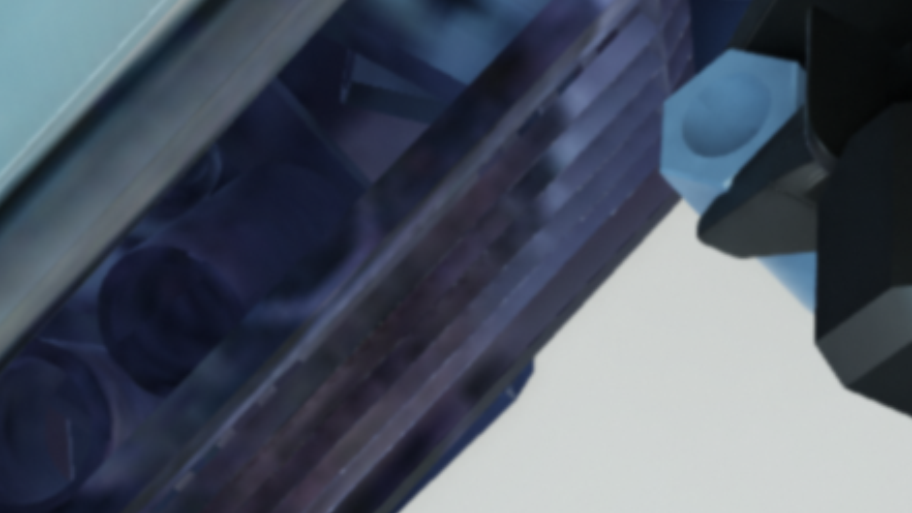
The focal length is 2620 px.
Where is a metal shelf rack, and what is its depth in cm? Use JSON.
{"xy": [52, 228], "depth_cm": 62.1}
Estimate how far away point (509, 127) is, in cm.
82.6
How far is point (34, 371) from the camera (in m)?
0.843
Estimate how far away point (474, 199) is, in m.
0.867
